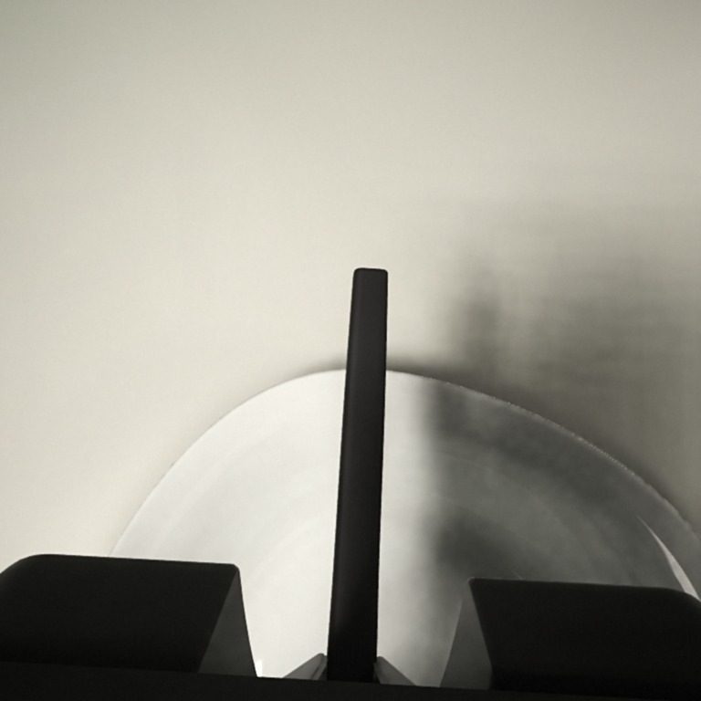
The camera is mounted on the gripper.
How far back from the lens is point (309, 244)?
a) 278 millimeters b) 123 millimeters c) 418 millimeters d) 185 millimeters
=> a)
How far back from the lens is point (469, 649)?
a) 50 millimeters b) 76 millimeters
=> a)
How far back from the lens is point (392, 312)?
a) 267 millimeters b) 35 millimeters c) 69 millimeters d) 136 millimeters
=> a)
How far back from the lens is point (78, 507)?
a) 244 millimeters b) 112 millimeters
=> a)
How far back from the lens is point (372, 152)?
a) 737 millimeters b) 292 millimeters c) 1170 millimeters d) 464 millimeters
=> b)
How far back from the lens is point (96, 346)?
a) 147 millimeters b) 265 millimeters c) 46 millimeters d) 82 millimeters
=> b)
